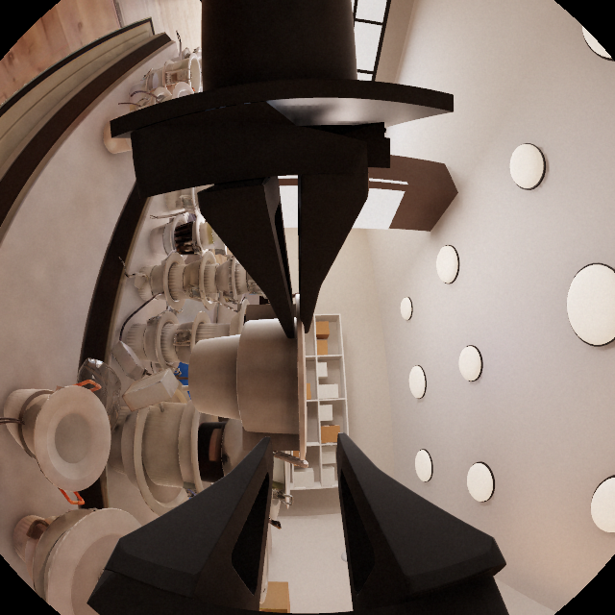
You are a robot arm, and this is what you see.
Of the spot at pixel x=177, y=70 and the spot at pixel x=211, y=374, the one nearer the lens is the spot at pixel x=211, y=374.
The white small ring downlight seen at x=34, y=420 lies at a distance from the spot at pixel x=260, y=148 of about 24.5 cm.
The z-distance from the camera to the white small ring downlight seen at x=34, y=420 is 12.0 cm.
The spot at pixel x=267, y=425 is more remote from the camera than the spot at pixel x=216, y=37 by 7.3 cm.
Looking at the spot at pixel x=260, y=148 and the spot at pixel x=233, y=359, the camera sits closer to the spot at pixel x=260, y=148.
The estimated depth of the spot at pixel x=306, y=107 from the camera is 6.8 cm.
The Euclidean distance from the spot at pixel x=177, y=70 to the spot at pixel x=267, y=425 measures 47.9 cm.
